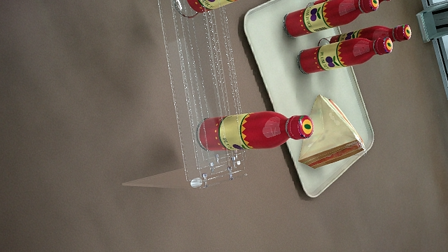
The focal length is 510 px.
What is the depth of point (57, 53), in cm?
68.8
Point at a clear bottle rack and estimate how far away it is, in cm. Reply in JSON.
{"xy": [214, 109], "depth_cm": 66.2}
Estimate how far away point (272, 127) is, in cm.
62.5
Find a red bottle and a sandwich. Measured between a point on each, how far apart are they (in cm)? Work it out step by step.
Red bottle: pixel (276, 131), depth ≈ 62.3 cm
Sandwich: pixel (328, 123), depth ≈ 96.6 cm
Offset in the image plane ≈ 13.4 cm
Depth offset = 96.6 - 62.3 = 34.3 cm
Distance = √(offset in the image plane² + depth offset²) = √(13.4² + 34.3²) = 36.8 cm
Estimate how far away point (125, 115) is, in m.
0.750
